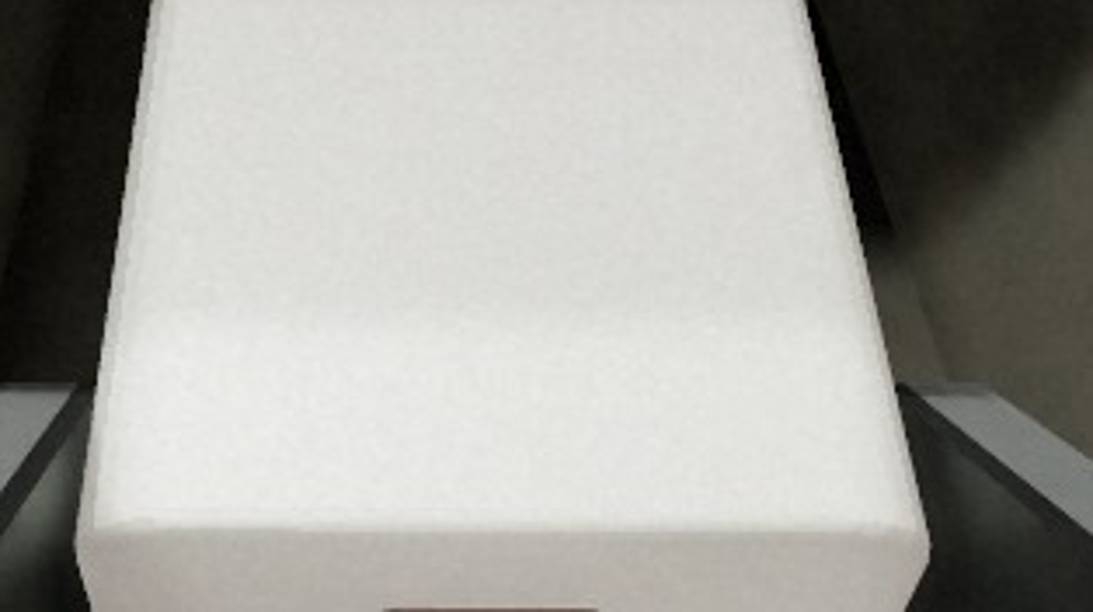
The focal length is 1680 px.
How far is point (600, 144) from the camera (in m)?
0.114
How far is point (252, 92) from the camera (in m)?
0.117
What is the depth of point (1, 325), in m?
0.178
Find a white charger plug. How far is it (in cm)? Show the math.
Location: (440, 453)
Edges: (115, 271), (866, 271)
Size in pixels = 866 - 115 = 751 px
Real size ≈ 4.8 cm
Distance from the camera = focal length · real size / size in pixels = 1680 · 4.8 / 751 = 10.7 cm
